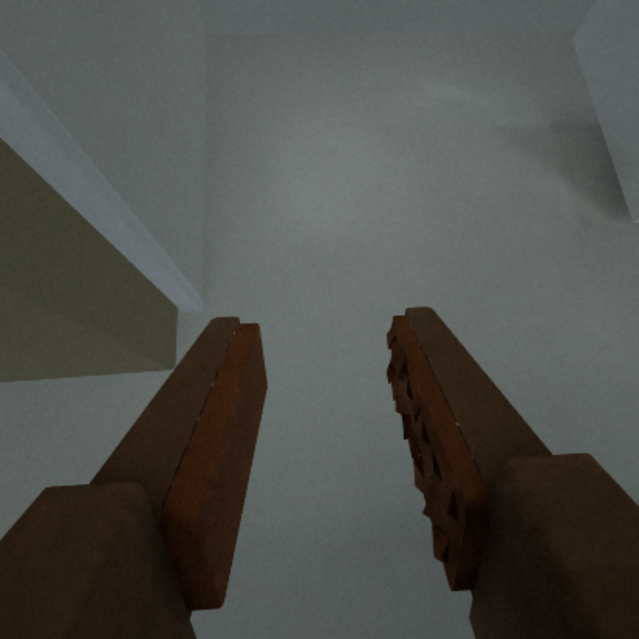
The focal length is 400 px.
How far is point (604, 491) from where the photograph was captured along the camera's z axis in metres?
0.025

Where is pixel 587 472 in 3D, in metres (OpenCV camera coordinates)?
(0.019, 0.011, 0.026)

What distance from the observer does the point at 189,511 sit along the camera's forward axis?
3.1 centimetres

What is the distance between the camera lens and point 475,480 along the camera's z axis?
0.032 metres

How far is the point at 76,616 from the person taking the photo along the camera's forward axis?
0.021 metres

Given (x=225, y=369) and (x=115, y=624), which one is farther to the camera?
(x=225, y=369)

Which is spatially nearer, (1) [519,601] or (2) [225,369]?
(1) [519,601]

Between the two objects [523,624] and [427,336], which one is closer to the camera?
[523,624]

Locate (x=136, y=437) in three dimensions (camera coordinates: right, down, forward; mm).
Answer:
(-17, 12, 39)

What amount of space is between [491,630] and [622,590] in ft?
0.054

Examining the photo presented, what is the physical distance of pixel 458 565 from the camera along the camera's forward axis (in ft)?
0.108

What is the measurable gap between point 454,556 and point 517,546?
0.40 inches

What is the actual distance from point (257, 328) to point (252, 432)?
0.015m

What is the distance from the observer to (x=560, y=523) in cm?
2.3

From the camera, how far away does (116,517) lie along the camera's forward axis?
0.086 ft

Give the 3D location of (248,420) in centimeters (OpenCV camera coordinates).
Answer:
(-0.9, 1.4, 5.0)

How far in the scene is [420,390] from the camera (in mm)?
45

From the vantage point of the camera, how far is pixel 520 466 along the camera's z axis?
27mm

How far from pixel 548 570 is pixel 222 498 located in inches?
1.07

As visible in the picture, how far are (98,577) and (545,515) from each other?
0.027m

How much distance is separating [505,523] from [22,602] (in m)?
0.030
